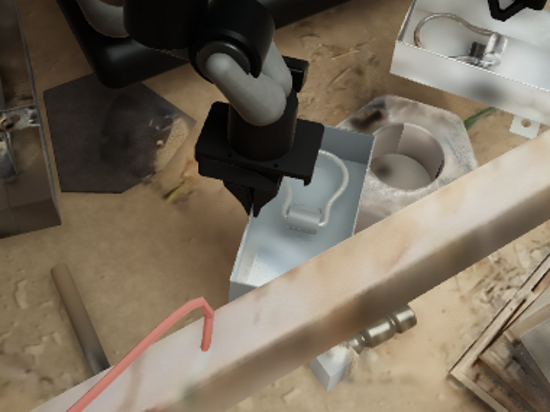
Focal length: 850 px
the red cord located at (91, 393)–the dark scrap sheet located at (109, 140) distance: 625 mm.
measured distance the surface at (410, 289) to the silver metal box located at (518, 62): 492 mm.
depth gap the silver metal box located at (518, 62) vs the red cord located at (91, 393): 509 mm.
depth at the surface at (405, 39): 918 mm.
3D distance between the surface at (405, 39) and the surface at (542, 360): 362 mm.
